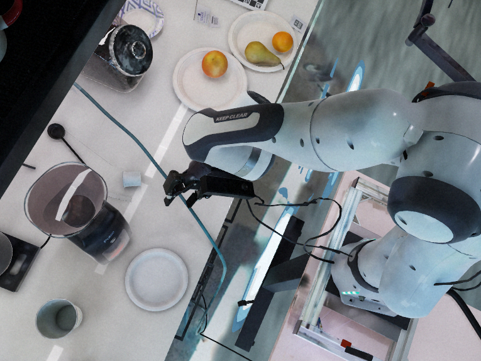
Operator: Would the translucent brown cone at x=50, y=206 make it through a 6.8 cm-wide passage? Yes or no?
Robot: No
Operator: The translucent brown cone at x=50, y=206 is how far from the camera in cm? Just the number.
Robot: 77.9
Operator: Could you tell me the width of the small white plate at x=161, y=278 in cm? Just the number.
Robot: 15.7
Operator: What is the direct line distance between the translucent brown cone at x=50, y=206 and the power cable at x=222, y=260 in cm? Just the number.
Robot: 51.7
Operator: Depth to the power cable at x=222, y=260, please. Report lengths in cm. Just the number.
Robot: 117.4
